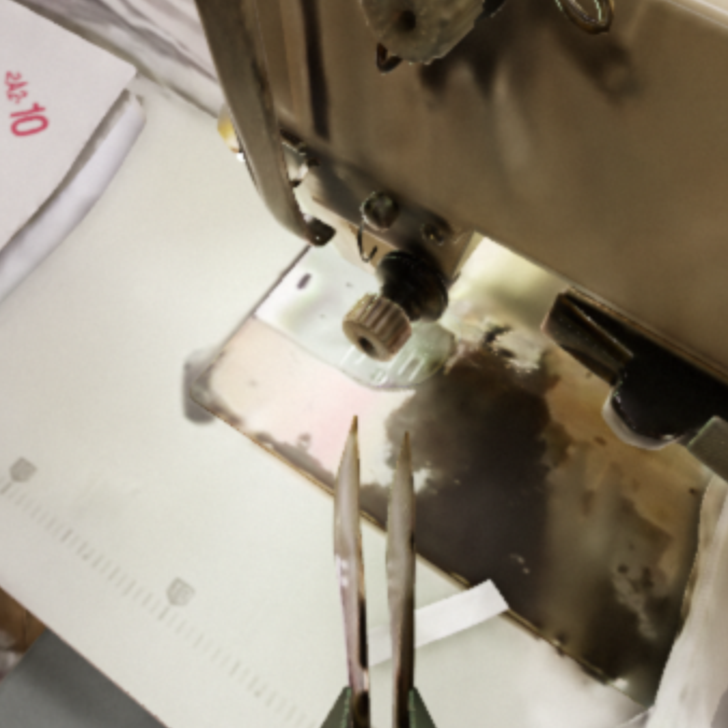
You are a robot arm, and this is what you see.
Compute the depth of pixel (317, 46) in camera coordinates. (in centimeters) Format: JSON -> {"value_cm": 11.4}
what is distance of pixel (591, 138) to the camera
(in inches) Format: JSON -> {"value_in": 3.5}
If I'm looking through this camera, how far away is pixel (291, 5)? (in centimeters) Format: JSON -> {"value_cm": 11.1}
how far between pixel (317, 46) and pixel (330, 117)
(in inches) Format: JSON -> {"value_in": 0.6}
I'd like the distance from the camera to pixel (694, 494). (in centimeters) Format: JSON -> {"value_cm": 24.0}
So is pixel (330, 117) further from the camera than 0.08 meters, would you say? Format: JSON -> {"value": true}
